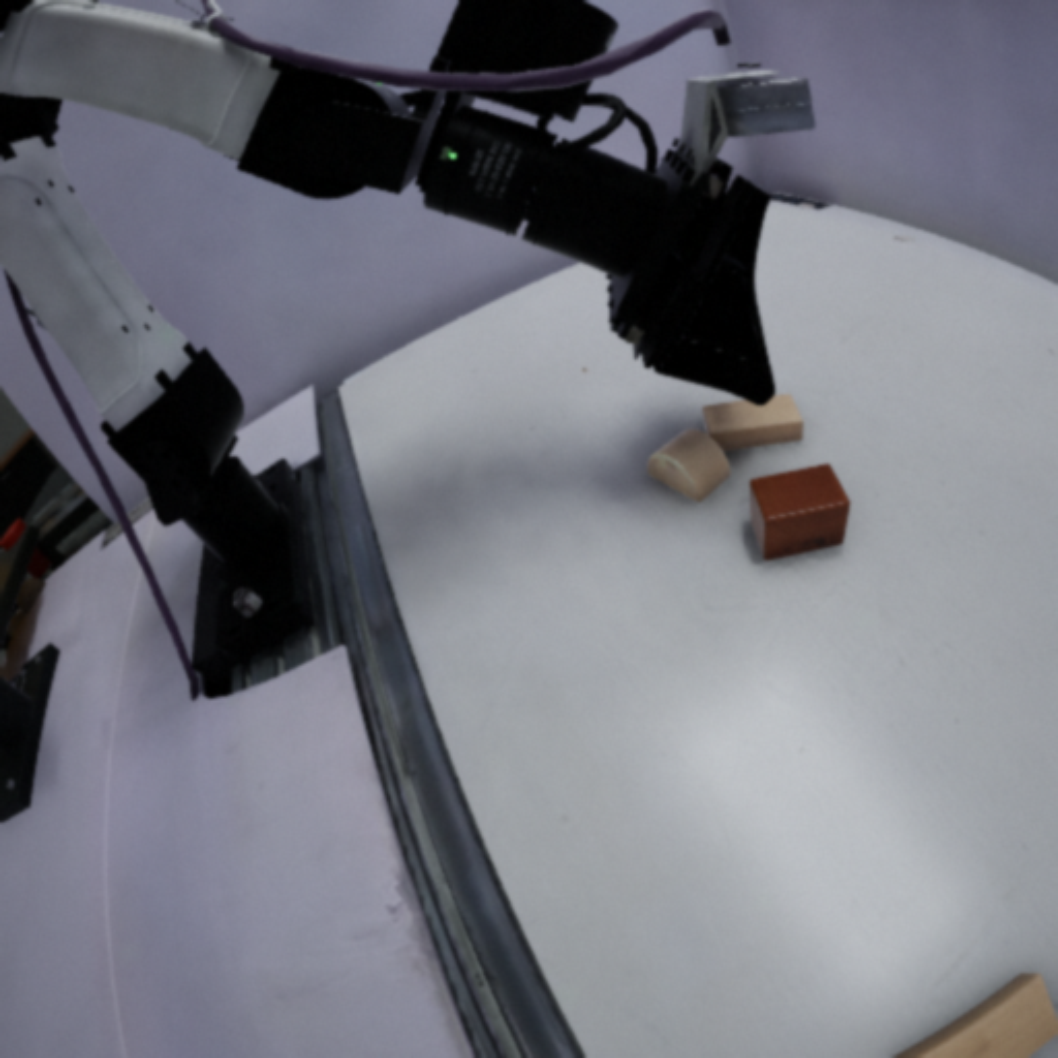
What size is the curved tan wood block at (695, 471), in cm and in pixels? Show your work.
True size ≈ 3.9 cm
Endpoints: (667, 443), (714, 490)
Size in the image = √((714 − 667)² + (490 − 443)²) = 66 px
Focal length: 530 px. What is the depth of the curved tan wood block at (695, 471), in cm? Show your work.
Depth = focal length × true size / size in the image = 530 × 3.9 / 66 = 31.3 cm
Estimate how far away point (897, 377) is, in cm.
31.3
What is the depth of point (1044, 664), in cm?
15.9
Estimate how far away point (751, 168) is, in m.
0.657
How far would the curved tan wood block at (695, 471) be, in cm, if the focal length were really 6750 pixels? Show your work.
Depth = focal length × true size / size in the image = 6750 × 3.9 / 66 = 398.9 cm
